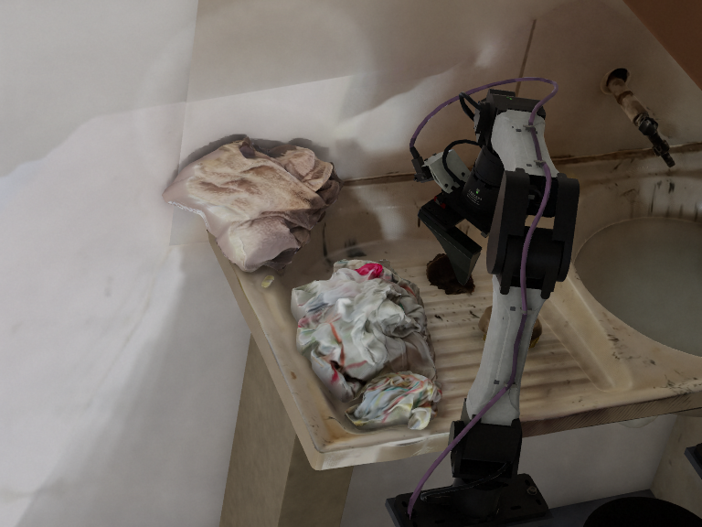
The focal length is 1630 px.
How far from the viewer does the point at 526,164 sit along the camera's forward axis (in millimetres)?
1976

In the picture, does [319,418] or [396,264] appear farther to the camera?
[396,264]

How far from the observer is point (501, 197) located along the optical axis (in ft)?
6.389

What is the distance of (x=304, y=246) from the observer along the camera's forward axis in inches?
101.34

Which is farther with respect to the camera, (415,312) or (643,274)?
(643,274)

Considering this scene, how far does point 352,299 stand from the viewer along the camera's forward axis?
2.350 metres

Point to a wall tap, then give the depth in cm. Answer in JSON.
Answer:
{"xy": [618, 84], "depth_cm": 265.3}

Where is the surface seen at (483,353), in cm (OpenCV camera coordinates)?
(16.7, 11.3, 204.3)

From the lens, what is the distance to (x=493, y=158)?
2.173 metres

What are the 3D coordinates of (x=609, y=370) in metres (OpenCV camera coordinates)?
(0.388, 0.160, 2.449)

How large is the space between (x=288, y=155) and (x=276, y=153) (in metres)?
0.020

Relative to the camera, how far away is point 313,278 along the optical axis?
2575 mm

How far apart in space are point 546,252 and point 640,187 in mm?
924

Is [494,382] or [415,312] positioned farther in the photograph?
[415,312]

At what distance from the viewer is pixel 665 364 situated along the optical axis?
2.445 metres

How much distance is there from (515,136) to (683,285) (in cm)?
77.4

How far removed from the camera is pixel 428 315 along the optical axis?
2511 mm

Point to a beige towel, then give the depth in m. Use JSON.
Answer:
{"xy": [262, 188], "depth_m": 2.429}

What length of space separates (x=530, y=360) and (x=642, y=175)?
52.3 centimetres
